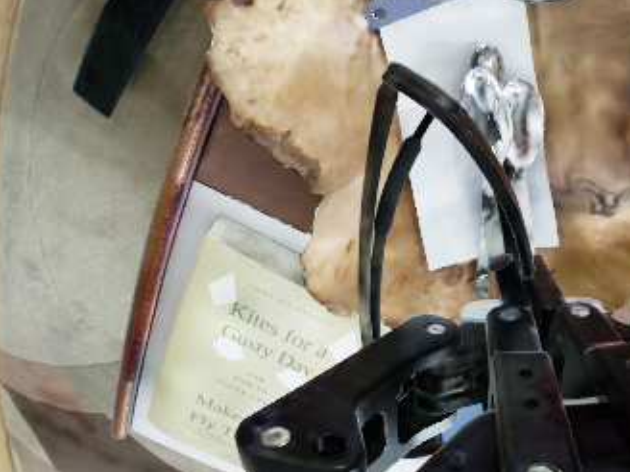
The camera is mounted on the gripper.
In camera coordinates, the spot at pixel x=431, y=213 has a depth of 0.29 m.
Of the spot at pixel x=37, y=340 and the spot at pixel x=458, y=400, the more remote from the camera is the spot at pixel x=37, y=340.
For the spot at pixel x=408, y=471 versus the spot at pixel x=406, y=432, the deeper object is the spot at pixel x=408, y=471.
Straight-line distance, the spot at pixel x=458, y=400 to the spot at pixel x=431, y=213: 0.18 m.
The spot at pixel x=160, y=426 has a depth from the camera of 0.42 m.
Along the camera's viewing axis, the spot at pixel x=456, y=112 is 0.13 m out.
The straight-line distance between the spot at pixel x=456, y=112 and the spot at pixel x=37, y=340 is 1.18 m.
